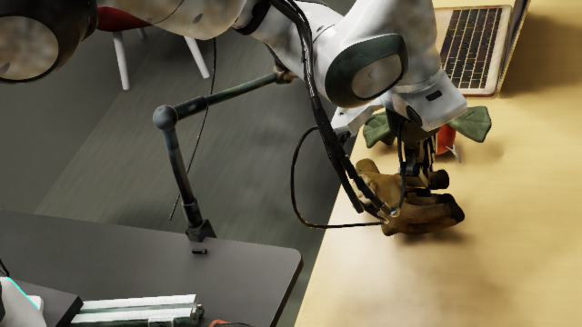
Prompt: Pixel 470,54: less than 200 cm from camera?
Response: Yes.

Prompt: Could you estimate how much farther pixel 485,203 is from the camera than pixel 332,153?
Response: Around 30.0 cm.

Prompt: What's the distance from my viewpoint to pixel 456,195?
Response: Around 111.3 cm.

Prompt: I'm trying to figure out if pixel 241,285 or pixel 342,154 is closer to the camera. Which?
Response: Pixel 342,154.

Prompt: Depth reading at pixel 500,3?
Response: Around 149.3 cm.

